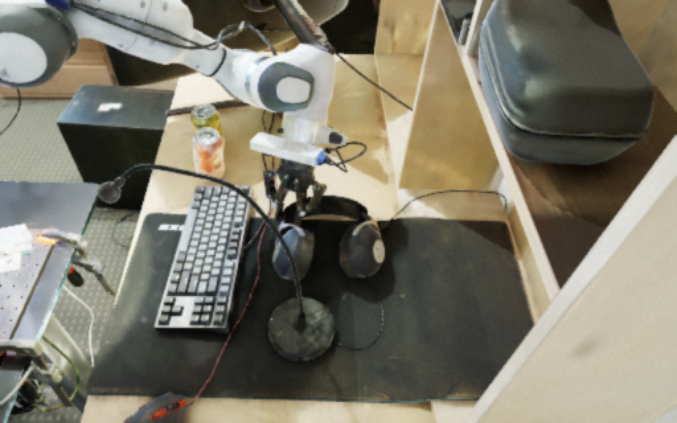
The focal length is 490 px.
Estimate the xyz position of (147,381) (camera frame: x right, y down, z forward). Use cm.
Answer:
(-32.7, 29.1, 83.7)

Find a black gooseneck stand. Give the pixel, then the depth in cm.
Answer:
(290, 327), 89.5 cm

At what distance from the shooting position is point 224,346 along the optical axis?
2.890ft

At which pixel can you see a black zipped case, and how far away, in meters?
(570, 73), 0.471 meters

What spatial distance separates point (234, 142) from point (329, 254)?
16.83 inches

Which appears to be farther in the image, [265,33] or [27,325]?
[265,33]

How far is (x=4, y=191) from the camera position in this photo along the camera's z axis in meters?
1.139

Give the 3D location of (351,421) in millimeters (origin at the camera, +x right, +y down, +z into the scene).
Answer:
(21, 350, 817)

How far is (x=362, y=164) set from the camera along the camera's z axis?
4.027 feet

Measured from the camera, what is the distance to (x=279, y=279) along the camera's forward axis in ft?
3.237

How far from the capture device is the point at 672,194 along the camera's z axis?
0.304 metres

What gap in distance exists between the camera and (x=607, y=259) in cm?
35.6

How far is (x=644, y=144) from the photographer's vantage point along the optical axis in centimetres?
56.5

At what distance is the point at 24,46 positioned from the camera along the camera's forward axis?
591 millimetres

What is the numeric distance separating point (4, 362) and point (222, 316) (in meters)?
0.396

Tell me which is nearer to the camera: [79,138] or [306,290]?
[306,290]

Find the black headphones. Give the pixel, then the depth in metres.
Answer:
[353,250], 0.933 metres

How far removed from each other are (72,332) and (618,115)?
1798 millimetres

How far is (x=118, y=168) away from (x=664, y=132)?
182.0 centimetres

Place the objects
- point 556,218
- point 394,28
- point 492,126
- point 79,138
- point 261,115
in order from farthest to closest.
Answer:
point 79,138, point 394,28, point 261,115, point 492,126, point 556,218
